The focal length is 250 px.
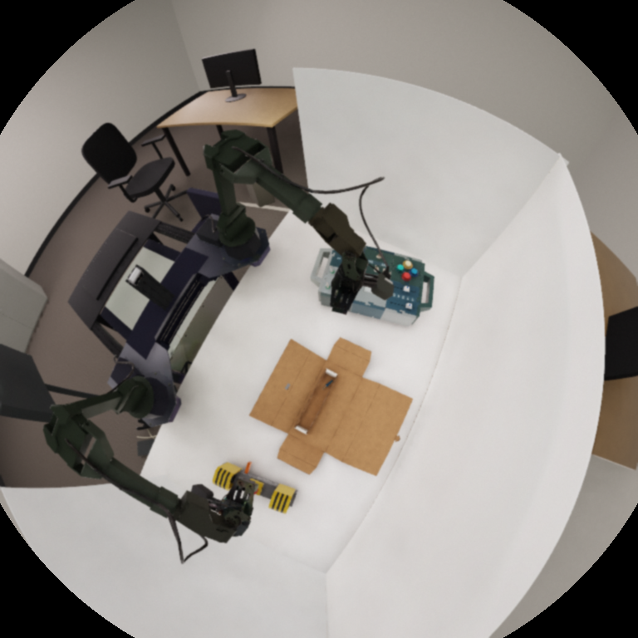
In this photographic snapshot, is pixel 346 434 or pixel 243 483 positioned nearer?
pixel 243 483

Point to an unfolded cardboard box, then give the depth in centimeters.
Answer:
(366, 407), 69.3 centimeters

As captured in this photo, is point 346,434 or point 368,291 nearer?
point 346,434

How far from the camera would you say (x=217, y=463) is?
0.670 metres

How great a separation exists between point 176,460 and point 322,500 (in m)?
0.498

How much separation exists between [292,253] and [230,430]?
2.139ft

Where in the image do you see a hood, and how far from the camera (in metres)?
(278, 495), 0.556 metres

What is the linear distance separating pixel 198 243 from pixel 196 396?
21.37 inches

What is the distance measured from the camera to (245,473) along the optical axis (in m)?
0.633

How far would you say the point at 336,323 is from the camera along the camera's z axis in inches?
32.18

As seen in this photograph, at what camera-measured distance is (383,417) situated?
653mm

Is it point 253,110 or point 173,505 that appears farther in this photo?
point 253,110

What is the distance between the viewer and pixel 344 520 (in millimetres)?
597

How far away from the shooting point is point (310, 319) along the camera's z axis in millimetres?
826

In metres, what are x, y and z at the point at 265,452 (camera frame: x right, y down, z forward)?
(-0.162, 0.403, 0.684)

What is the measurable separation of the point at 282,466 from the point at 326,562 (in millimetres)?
378

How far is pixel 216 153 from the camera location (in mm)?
378

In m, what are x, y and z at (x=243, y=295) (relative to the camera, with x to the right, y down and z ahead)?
(-0.265, -0.084, 0.867)

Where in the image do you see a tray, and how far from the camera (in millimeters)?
(311, 411), 719 millimeters

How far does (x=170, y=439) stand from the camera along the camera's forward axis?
2.284 feet
